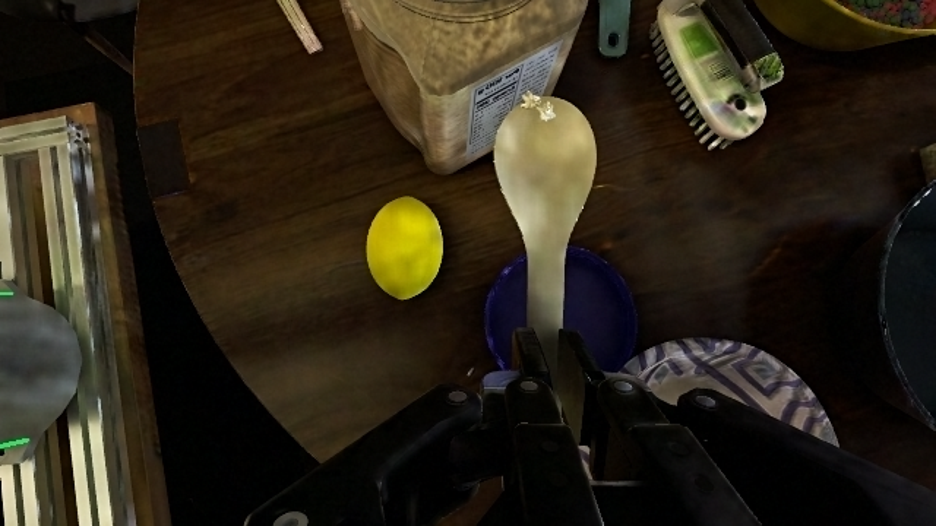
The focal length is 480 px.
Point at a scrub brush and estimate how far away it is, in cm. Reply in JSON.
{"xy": [729, 104], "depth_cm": 31.0}
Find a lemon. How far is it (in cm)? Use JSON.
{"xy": [395, 243], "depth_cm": 27.1}
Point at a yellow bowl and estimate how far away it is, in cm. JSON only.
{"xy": [810, 16], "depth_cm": 30.7}
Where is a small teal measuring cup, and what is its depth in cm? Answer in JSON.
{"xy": [614, 12], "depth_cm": 33.5}
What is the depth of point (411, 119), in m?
0.288
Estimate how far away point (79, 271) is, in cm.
51.3
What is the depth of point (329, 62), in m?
0.336
